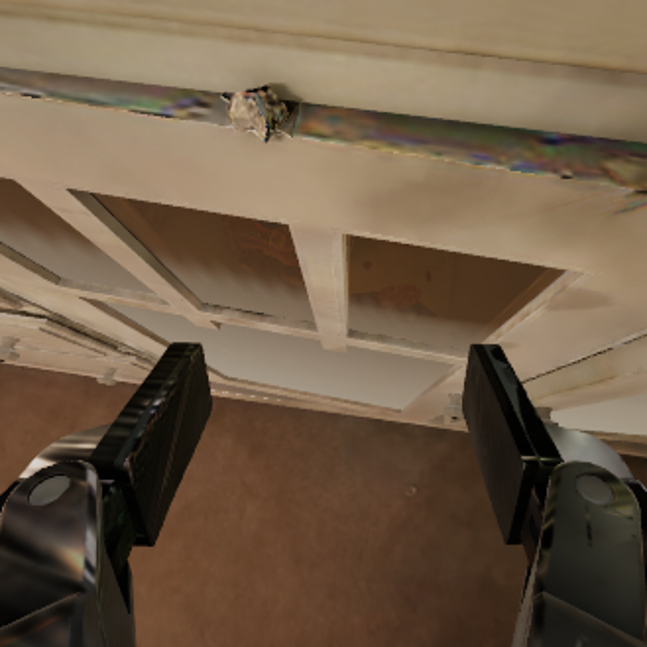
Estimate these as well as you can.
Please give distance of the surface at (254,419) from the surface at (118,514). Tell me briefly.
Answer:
Around 40.2 inches.
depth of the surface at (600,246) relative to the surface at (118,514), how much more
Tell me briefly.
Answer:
2.7 inches.
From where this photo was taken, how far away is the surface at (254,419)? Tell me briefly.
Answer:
I'd estimate 42.4 inches.
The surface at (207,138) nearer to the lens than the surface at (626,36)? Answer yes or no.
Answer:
No
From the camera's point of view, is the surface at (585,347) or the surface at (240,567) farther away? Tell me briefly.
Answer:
The surface at (240,567), it's more distant.
